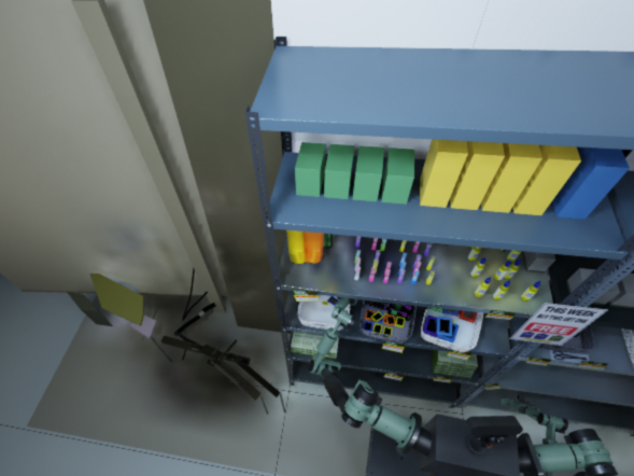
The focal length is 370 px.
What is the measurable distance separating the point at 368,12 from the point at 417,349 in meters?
1.697

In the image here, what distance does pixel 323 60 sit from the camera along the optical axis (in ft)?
3.901

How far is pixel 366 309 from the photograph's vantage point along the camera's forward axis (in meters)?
1.934

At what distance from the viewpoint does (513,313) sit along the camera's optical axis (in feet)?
4.875

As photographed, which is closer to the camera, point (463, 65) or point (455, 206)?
point (463, 65)

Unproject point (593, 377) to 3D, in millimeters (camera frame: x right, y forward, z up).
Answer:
(1550, 2086, -808)

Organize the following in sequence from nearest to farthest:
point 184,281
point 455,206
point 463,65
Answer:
point 463,65, point 455,206, point 184,281

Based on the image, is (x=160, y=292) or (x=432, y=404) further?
(x=160, y=292)

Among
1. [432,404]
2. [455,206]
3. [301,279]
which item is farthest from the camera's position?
[432,404]

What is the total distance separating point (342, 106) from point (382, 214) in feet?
1.321

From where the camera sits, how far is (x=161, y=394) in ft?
7.944

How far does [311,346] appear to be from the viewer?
2.117 metres

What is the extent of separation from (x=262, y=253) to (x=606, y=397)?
81.00 inches

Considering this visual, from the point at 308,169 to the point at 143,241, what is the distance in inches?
68.12

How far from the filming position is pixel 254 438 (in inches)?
87.97

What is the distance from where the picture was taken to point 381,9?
1.189 meters

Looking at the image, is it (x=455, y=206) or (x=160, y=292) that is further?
(x=160, y=292)

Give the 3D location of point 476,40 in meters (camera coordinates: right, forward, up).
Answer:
(0.442, 1.218, 0.539)

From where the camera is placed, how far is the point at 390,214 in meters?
1.299

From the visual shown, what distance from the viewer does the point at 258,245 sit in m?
2.023

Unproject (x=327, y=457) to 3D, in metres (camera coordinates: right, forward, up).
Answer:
(0.064, 2.172, -1.432)

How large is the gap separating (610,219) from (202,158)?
1.505 metres

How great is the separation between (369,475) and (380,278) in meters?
1.123
